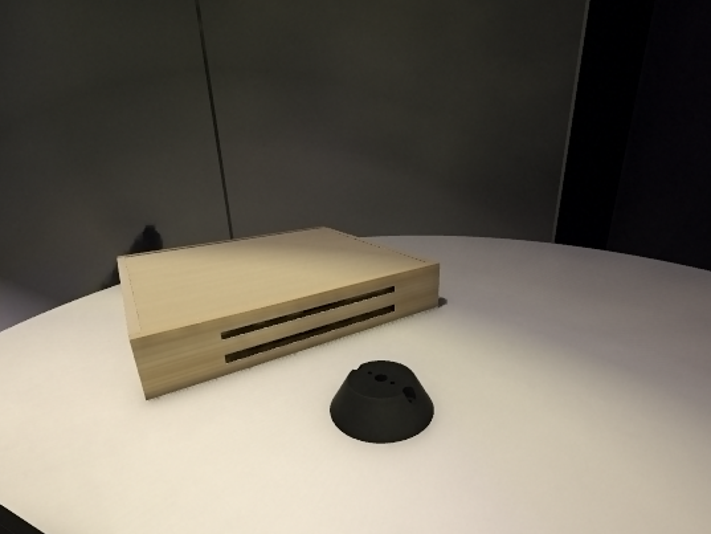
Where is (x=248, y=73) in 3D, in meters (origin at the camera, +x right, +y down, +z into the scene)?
(-0.270, -0.482, 0.995)

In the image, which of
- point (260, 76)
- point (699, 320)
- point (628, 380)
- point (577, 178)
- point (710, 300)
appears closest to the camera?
point (628, 380)

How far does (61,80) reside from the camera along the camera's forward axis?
3.231 feet

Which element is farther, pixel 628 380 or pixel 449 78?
pixel 449 78

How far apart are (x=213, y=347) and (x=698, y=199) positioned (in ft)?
3.586

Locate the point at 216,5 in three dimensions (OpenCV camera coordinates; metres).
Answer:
(-0.331, -0.617, 0.953)

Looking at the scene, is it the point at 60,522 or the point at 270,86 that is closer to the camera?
the point at 60,522

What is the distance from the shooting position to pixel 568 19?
3.239 ft

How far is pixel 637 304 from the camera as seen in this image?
1.377 feet

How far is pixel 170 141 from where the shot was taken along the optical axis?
1034 mm

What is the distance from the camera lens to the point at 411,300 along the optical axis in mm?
406

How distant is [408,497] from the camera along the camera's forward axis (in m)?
0.194

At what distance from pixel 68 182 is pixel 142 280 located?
0.888 m

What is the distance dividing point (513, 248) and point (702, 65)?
68.2cm

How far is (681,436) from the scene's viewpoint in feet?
0.746

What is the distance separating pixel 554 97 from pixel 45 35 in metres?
1.280

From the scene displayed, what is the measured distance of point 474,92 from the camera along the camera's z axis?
102.7 cm
